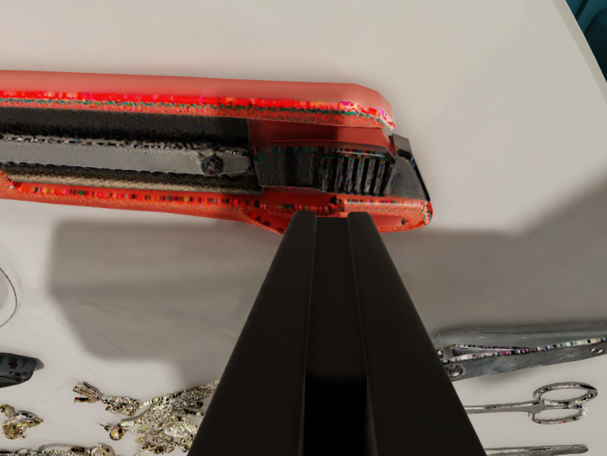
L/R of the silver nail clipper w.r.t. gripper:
right
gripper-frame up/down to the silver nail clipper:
0.071 m down
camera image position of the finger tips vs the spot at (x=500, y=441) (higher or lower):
higher
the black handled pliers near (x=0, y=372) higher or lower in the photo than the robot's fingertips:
lower
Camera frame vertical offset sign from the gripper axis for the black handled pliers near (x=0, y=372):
down
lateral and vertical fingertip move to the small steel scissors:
0.105 m to the right and 0.124 m down
